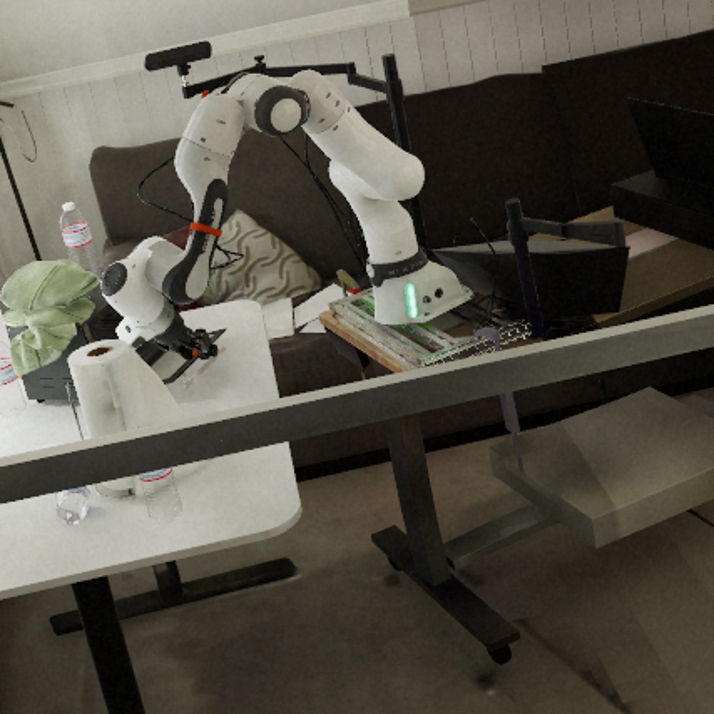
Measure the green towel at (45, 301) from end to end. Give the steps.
Physical size ≈ 24.4 cm
Edges: (10, 349), (75, 262)
Size in the image = sqrt((75 - 10)^2 + (349 - 262)^2) = 109 px
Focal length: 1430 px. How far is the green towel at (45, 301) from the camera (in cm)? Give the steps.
Depth = focal length * physical size / size in the image = 1430 * 24.4 / 109 = 320.1 cm
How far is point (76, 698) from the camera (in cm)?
347.2
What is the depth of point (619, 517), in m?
3.339
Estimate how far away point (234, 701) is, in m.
3.346
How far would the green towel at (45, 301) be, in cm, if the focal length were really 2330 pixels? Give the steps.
Depth = focal length * physical size / size in the image = 2330 * 24.4 / 109 = 521.6 cm
